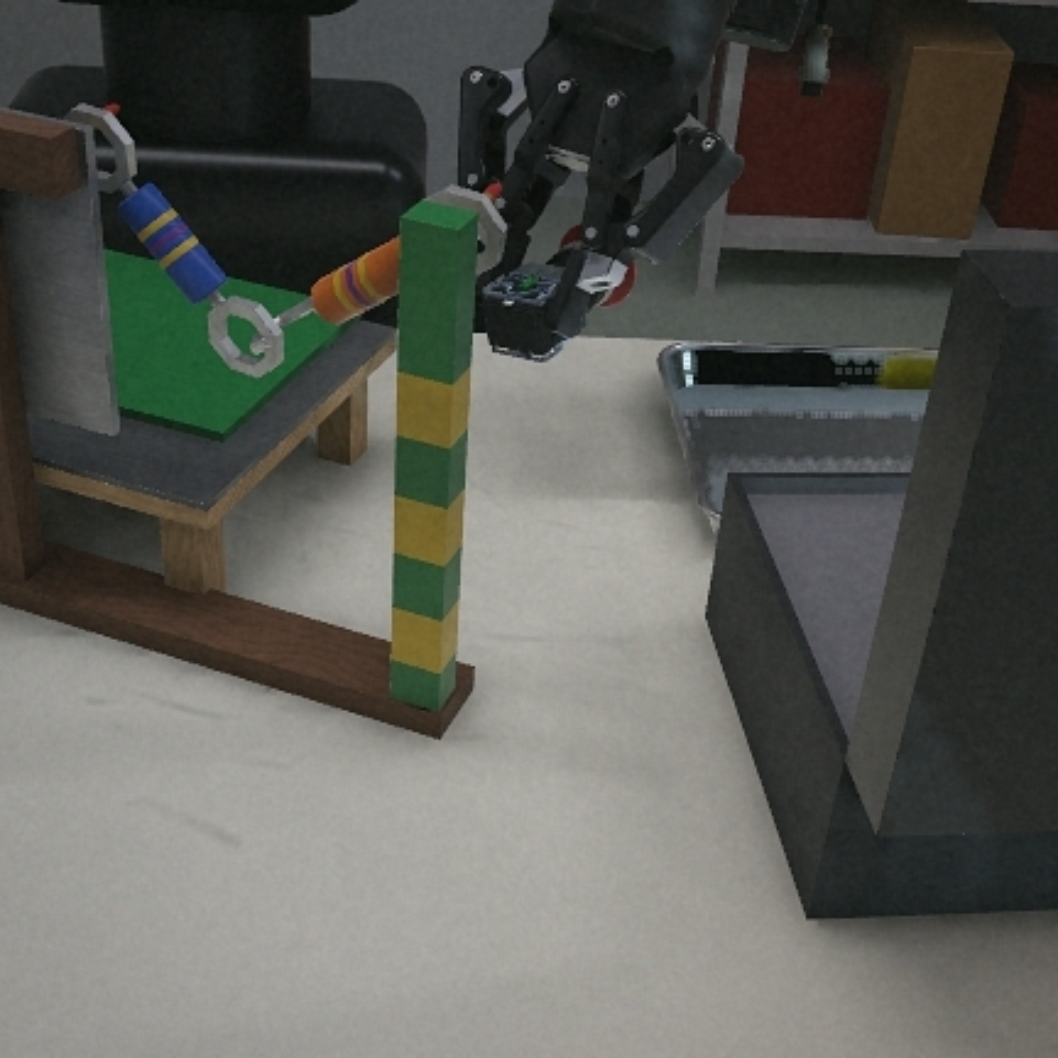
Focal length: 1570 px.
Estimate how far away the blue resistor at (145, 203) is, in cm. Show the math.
Actual span: about 11.4 cm
Endpoints: (74, 107), (270, 369)
Span in pixels = sqrt((270 - 74)^2 + (369 - 107)^2) = 327 px
Distance from the camera = focal length * actual span / span in pixels = 1570 * 11.4 / 327 = 54.7 cm
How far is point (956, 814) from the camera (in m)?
0.458
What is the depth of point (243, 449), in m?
0.632
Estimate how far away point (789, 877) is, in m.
0.544
